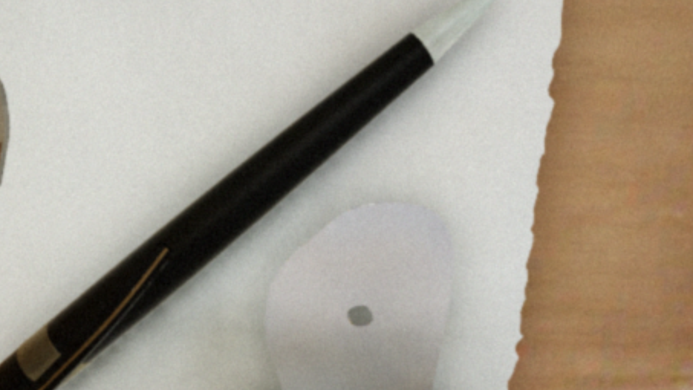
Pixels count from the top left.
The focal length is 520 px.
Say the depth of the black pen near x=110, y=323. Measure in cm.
10.5 cm
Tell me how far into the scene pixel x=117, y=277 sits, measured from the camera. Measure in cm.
10.8 cm
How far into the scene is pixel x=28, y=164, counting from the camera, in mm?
118 mm
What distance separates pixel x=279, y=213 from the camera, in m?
0.116 m
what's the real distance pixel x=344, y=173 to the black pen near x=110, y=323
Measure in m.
0.056 m
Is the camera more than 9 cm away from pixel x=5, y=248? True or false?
true
